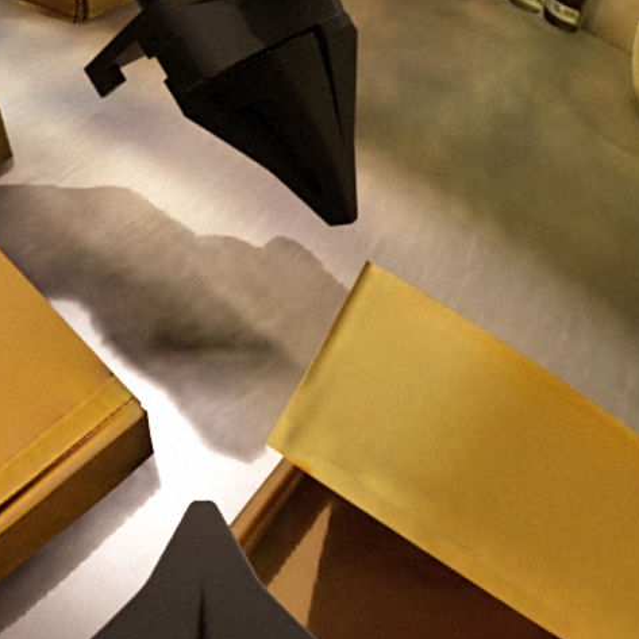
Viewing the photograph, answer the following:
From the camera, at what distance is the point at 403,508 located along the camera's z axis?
0.115 m

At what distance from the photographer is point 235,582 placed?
7.0 centimetres

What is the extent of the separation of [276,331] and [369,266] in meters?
0.168

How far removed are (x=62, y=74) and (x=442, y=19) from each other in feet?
1.172

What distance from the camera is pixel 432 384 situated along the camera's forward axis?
11.6 cm

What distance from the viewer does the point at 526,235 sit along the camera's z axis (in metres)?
0.355

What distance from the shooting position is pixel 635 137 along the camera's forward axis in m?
0.460

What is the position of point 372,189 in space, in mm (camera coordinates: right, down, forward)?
(34, -78, 354)

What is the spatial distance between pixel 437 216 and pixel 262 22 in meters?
0.202

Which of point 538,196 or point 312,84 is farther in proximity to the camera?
point 538,196

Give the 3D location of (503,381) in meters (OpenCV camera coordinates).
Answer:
(0.037, 0.012, 0.114)

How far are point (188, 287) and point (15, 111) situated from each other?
20.6 centimetres

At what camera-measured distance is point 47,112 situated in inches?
14.16

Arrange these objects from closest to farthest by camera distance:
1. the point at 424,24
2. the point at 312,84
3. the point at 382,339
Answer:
1. the point at 382,339
2. the point at 312,84
3. the point at 424,24

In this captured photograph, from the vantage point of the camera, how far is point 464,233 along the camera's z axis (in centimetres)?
34.6

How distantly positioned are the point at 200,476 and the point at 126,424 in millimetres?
48

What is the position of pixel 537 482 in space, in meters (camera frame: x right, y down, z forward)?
(0.045, 0.032, 0.111)

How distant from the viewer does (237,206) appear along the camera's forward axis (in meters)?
0.329

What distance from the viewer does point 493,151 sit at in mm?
400

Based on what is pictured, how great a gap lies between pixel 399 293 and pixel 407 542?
150mm

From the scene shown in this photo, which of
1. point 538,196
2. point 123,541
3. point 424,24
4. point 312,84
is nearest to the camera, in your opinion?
point 312,84

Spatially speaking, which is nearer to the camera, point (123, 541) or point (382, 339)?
point (382, 339)
